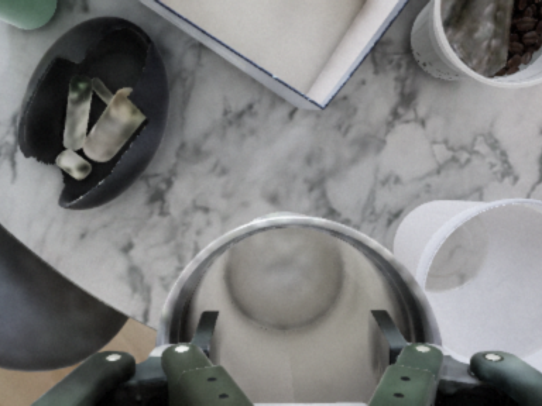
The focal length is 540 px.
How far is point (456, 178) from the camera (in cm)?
45.6
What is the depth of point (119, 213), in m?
0.457
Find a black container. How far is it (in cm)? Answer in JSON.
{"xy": [86, 74], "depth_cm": 43.7}
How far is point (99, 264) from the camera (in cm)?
46.2
